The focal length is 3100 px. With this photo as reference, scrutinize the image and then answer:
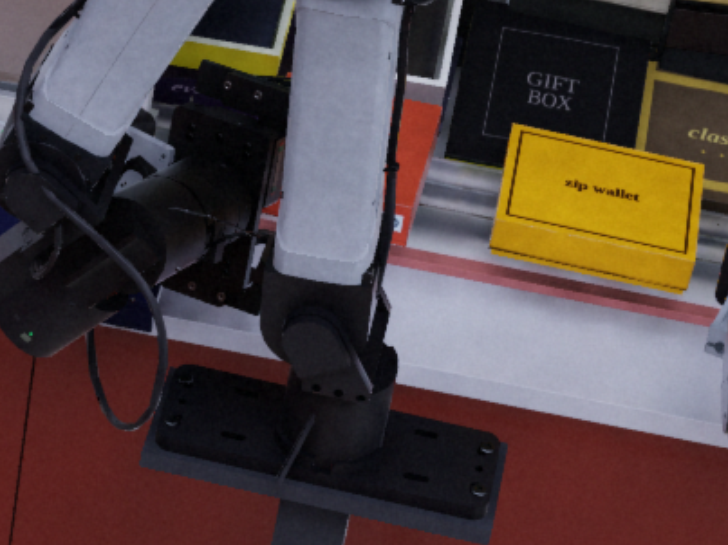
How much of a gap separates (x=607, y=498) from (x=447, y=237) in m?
0.20

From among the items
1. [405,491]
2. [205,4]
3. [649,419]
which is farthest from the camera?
[649,419]

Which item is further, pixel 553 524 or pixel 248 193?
pixel 553 524

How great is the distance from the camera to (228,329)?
1923 mm

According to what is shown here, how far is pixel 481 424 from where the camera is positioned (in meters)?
1.96

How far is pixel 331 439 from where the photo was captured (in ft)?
5.89

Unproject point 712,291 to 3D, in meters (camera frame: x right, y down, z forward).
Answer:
(0.225, 0.012, 1.996)

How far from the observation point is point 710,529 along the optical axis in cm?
199.1

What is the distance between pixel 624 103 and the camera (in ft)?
6.82

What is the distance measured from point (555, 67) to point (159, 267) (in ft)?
1.47

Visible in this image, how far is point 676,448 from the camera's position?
6.414 feet

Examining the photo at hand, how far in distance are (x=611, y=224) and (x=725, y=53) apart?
212mm

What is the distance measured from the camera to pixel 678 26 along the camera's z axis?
2.09 metres

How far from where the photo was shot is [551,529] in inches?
78.96

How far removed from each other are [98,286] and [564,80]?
45.6 cm

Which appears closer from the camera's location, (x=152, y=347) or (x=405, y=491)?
(x=405, y=491)

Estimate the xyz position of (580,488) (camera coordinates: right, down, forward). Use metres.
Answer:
(0.139, 0.138, 1.982)

